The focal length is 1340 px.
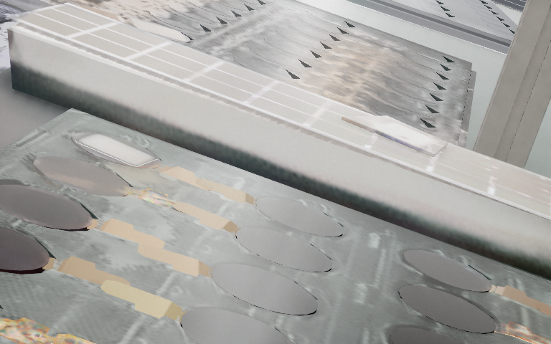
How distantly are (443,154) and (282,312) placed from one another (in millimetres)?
258

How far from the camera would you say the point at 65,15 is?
0.735 m

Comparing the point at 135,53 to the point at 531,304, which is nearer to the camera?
the point at 531,304

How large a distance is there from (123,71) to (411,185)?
0.153 m

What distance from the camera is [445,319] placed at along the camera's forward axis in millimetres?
529

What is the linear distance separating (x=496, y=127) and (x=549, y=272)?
18.9 centimetres

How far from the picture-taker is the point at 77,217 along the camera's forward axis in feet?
1.649

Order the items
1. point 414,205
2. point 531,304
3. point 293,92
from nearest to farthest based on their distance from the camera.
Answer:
point 531,304 → point 414,205 → point 293,92

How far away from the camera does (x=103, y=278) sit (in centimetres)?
45.1

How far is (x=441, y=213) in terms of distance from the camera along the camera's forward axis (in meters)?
0.664

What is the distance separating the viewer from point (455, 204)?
66.2 centimetres

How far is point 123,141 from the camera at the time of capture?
0.621m

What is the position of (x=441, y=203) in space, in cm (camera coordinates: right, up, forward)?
(8.2, -1.6, 66.3)

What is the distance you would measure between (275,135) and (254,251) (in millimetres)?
142

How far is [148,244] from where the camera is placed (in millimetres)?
497

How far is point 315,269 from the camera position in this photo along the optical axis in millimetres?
535

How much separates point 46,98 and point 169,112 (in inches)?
2.51

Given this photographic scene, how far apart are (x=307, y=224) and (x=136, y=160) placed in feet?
0.266

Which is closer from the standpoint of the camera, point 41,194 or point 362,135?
point 41,194

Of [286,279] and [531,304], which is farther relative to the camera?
[531,304]

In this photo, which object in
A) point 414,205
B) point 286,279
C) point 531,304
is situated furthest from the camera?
point 414,205

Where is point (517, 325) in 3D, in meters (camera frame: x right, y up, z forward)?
(0.099, -0.063, 0.549)

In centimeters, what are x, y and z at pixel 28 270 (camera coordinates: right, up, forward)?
(-8.1, -3.2, 43.9)
